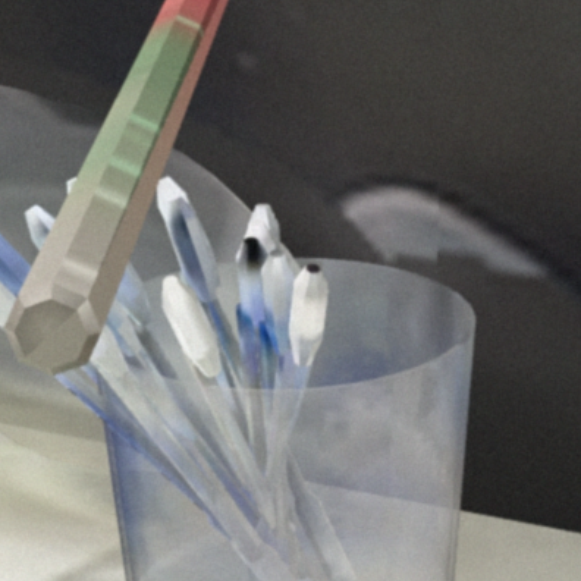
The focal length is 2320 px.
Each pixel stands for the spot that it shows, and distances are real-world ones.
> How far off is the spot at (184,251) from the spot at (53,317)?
32.7 cm.
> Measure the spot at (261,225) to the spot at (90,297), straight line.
31.3 cm.
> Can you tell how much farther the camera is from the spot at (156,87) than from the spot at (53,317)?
2.1 cm.
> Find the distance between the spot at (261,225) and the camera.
37.4 cm.
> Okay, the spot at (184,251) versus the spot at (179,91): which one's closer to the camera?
The spot at (179,91).
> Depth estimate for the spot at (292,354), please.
37.0 cm.
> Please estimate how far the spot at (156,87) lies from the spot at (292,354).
28.8 cm.
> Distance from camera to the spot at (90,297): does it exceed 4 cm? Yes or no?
Yes.
